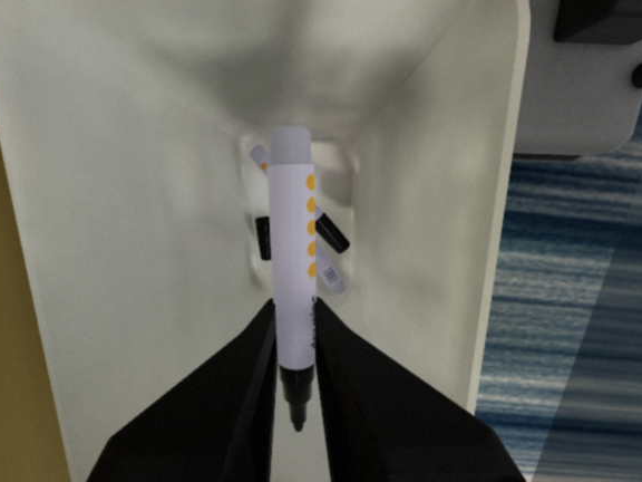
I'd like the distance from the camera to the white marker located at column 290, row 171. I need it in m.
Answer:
Roughly 0.089 metres.
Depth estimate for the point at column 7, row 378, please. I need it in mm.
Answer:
Roughly 81 millimetres.
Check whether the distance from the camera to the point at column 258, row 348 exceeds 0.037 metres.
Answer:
Yep.
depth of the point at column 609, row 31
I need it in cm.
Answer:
Roughly 45.0 centimetres.
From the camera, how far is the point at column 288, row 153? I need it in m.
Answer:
Roughly 0.088 metres.
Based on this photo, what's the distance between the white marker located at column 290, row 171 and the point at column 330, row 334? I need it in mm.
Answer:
Roughly 51 millimetres.
